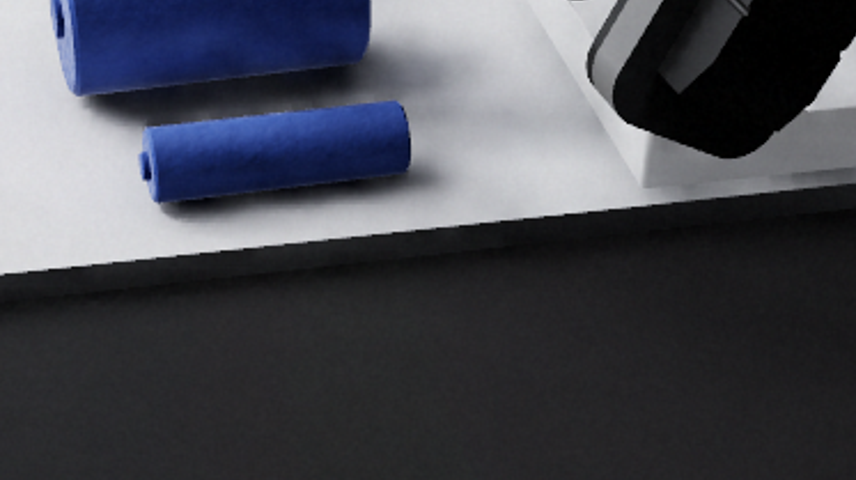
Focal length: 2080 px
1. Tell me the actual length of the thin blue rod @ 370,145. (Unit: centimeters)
5.1 cm
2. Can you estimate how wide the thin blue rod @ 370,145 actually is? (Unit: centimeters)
1.4 cm
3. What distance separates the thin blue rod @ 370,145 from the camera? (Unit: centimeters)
39.3 cm
